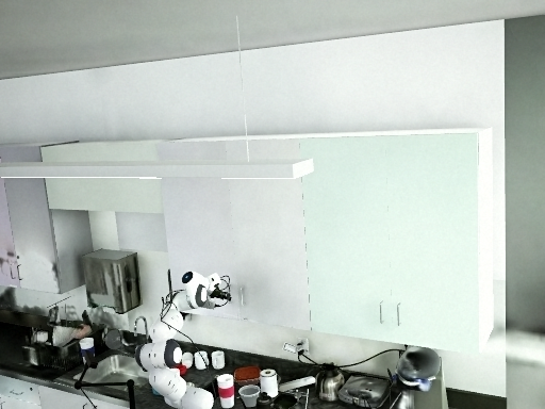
Operator: How far back from the lens is the white travel cup located at (226, 402)? Report lengths in metres.
Robot: 3.26 m
Operator: Is the silver pot located at (325, 379) less than 2 m from the camera?
Robot: no
Operator: What's the depth to the black dish rack located at (56, 355)? Report lengths in metres.
Robot: 3.90 m
Operator: How far away from the viewer does the sandwich grill located at (377, 388) sit? Report lengths in metres.
Robot: 3.18 m
